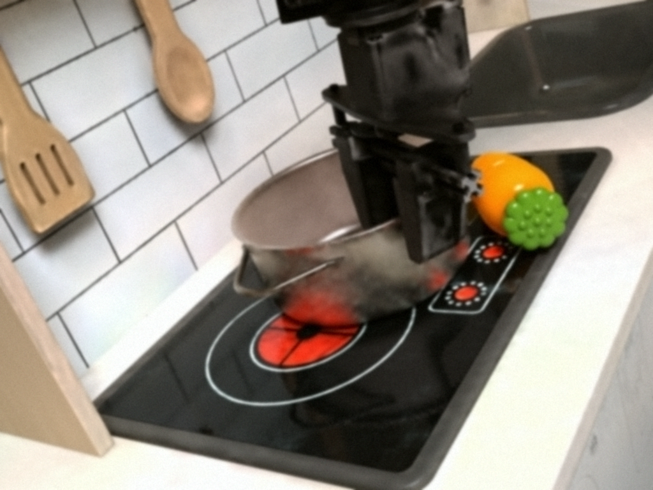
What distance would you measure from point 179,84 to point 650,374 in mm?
310

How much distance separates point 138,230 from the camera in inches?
18.47

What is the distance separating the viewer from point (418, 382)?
12.92 inches

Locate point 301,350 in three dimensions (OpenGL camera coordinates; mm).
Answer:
(-12, -51, -378)

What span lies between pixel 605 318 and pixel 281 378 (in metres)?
0.145

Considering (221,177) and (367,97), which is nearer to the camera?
(367,97)

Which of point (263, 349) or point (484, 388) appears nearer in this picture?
point (484, 388)

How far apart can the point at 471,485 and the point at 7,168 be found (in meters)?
0.258

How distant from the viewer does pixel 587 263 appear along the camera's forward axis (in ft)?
1.225

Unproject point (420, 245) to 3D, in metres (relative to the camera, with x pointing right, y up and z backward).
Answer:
(0.039, 0.000, -0.330)

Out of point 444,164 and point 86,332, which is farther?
point 86,332

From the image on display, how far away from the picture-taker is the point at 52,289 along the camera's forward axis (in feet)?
1.383

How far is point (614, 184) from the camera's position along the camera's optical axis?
433 millimetres

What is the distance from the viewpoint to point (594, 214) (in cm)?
41.2

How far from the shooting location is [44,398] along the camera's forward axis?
0.356 meters

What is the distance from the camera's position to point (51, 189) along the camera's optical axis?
397 millimetres

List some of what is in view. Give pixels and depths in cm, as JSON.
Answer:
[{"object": "wooden spoon", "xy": [186, 71], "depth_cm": 47.4}, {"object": "wooden slotted spatula", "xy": [53, 193], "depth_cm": 39.8}]

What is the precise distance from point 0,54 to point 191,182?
15.6 cm
